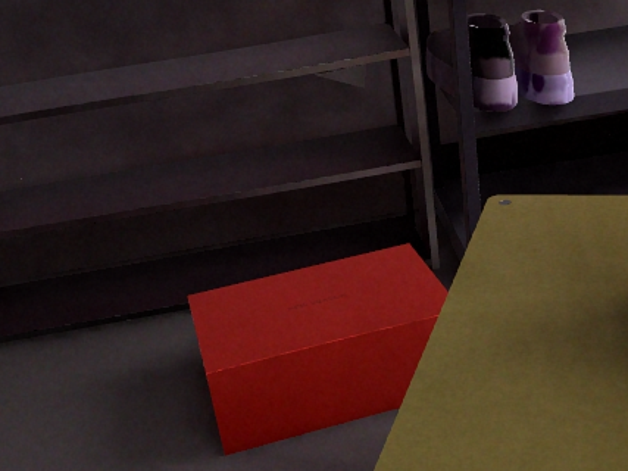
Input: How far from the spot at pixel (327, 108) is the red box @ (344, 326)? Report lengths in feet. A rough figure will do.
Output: 2 ft
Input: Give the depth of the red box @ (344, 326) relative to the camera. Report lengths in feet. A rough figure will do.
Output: 4 ft
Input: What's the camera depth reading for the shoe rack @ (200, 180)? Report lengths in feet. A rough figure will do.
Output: 5 ft
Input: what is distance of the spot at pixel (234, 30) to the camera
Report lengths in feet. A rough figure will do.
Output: 5 ft
